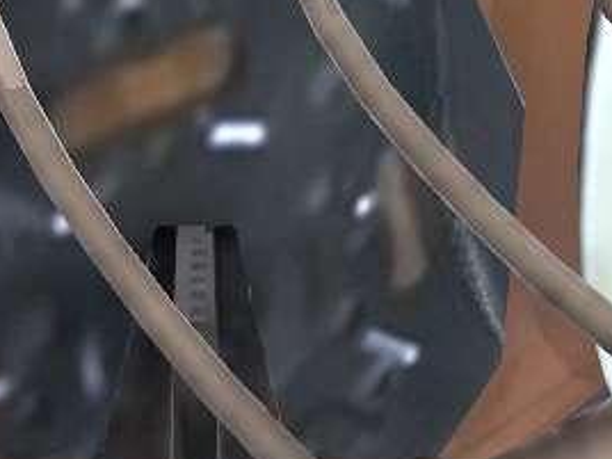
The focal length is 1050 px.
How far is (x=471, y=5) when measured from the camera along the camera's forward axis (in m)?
0.169

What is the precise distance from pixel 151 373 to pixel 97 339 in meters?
0.040

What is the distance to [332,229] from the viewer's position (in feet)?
0.561

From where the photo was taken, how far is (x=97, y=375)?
0.156 m

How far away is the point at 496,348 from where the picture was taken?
0.675 ft

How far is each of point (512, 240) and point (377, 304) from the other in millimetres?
141

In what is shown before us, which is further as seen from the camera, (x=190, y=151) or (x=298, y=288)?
(x=298, y=288)

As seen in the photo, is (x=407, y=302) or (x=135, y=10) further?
(x=407, y=302)

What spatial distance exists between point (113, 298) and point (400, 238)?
53mm

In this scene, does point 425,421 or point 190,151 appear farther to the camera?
point 425,421

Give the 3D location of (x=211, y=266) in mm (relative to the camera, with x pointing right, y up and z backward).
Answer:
(-13, -5, -142)

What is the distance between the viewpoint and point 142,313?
3.8cm

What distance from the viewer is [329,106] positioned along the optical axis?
0.528ft

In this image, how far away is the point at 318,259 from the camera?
17.2 cm

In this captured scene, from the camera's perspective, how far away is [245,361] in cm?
11.9

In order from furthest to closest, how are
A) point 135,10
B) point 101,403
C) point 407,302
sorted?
point 407,302 → point 101,403 → point 135,10

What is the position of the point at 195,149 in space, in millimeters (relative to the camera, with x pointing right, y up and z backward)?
(-16, 12, -150)

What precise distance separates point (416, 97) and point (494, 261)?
41 mm

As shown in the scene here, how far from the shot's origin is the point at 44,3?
129mm

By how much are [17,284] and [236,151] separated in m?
0.037

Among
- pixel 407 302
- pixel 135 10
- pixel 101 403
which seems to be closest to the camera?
pixel 135 10

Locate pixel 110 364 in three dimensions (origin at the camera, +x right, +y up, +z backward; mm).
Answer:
(-29, -20, -156)

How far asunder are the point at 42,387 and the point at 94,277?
18mm
